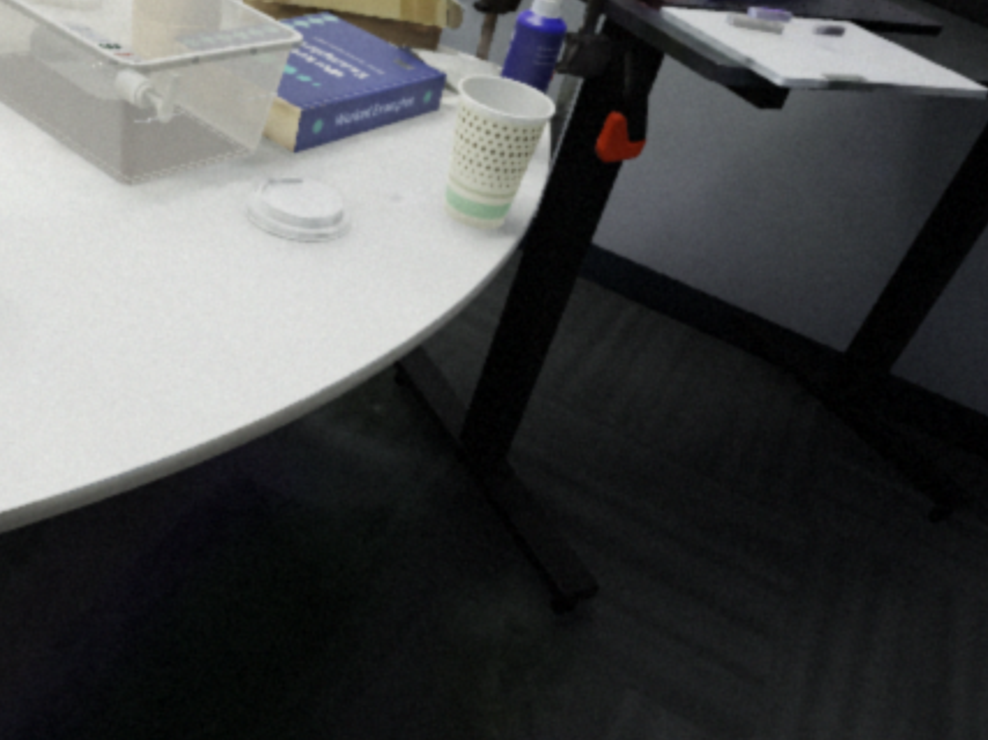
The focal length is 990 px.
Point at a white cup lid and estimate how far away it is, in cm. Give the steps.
Pixel: (306, 209)
Endpoints: (245, 198), (351, 220)
Size in the image = √((351 − 245)² + (220 − 198)²) = 108 px
True size ≈ 9.2 cm
Depth = focal length × true size ÷ size in the image = 990 × 9.2 ÷ 108 = 84.3 cm
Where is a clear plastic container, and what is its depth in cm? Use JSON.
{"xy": [116, 130], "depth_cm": 80.4}
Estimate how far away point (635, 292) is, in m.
2.372
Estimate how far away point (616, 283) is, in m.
2.385
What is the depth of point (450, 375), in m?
1.992
